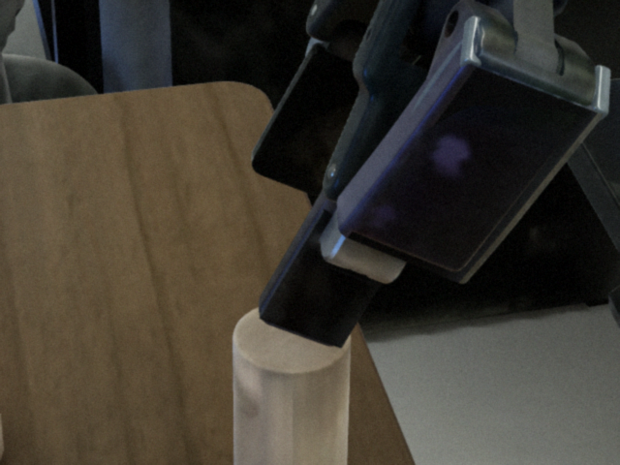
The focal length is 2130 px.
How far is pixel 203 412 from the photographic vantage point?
64.4cm

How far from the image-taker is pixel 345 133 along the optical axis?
45.9 cm

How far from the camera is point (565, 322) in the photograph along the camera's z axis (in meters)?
1.84

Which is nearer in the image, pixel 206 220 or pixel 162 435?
pixel 162 435

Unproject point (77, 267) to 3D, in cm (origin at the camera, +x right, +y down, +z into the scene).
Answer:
(-7.7, 1.2, 70.4)

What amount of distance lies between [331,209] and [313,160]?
2.67 inches

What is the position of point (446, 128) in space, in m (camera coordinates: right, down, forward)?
(0.027, -0.020, 0.415)

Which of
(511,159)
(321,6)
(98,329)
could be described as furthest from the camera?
(98,329)

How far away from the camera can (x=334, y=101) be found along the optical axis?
0.52 meters

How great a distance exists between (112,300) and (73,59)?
1.35 meters

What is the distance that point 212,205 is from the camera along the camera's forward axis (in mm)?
735

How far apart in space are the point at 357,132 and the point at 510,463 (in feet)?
4.15

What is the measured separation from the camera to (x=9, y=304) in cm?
68.7

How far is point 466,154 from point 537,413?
4.401 feet

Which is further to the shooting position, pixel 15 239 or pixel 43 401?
pixel 15 239

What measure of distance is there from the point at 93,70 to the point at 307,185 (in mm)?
1584

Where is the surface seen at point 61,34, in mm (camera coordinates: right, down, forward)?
(-233, -186, 2001)

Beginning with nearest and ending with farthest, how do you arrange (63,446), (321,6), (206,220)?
(321,6) < (63,446) < (206,220)

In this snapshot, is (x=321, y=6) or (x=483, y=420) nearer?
(x=321, y=6)

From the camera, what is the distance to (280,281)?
18.75 inches

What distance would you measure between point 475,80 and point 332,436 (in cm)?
15.4

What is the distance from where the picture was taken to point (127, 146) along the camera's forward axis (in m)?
0.77

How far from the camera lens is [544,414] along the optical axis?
1741mm
